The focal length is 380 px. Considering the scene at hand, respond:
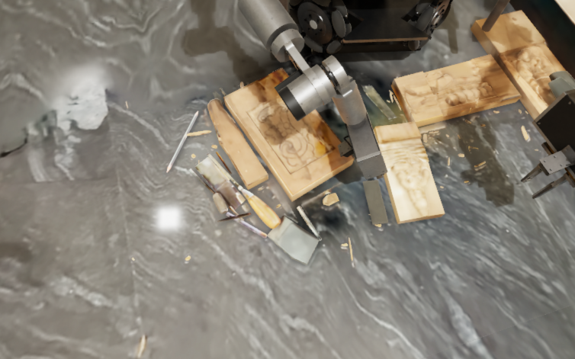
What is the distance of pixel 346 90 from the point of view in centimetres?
58.0

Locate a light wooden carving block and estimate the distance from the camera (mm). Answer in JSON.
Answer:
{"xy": [419, 203], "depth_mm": 822}

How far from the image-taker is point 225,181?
87.0cm

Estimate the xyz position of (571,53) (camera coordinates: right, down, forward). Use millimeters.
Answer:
(723, -320, 964)

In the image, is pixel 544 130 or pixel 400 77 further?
pixel 400 77

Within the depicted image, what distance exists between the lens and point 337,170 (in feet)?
2.826

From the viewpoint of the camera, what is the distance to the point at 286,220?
0.825 metres

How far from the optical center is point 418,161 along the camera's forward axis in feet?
2.823

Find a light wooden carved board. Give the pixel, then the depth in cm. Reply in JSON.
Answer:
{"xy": [414, 94], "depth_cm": 94.3}

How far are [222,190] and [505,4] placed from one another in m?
0.720

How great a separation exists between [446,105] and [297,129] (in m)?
0.378

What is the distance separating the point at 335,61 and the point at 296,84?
0.065 metres

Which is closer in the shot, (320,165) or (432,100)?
(320,165)

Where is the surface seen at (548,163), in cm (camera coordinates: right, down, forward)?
(41.1, -2.5, 59.6)

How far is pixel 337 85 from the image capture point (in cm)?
56.6

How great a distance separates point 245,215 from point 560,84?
0.800m

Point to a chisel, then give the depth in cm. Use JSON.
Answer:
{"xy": [271, 217], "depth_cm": 80.6}

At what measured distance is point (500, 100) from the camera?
943mm

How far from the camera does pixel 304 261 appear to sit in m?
0.789
